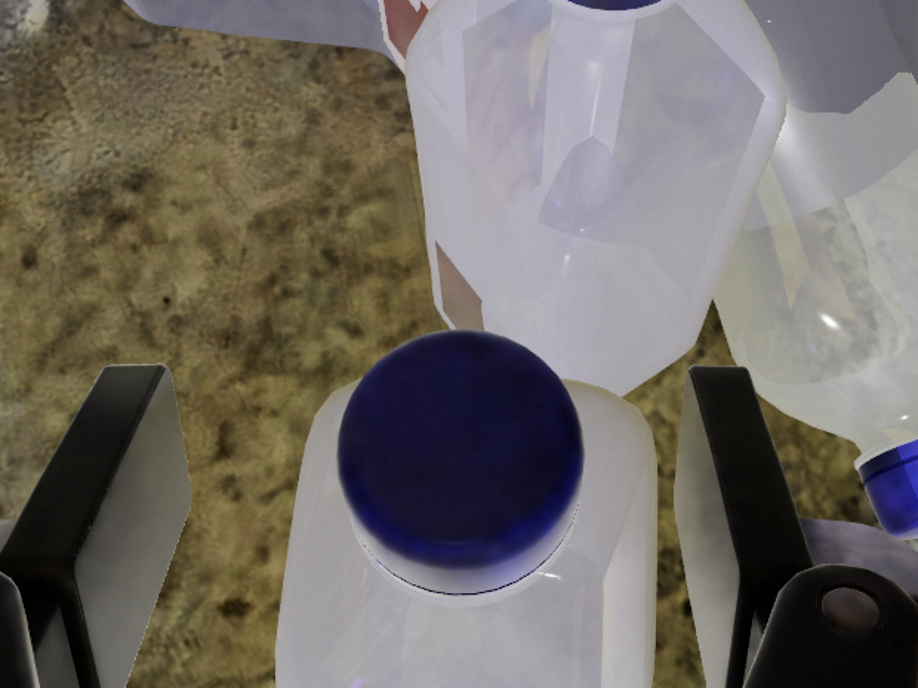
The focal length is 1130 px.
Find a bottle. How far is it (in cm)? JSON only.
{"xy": [584, 207], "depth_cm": 20.1}
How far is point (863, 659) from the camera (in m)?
0.087
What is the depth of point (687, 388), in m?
0.130
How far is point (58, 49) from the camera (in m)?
0.378
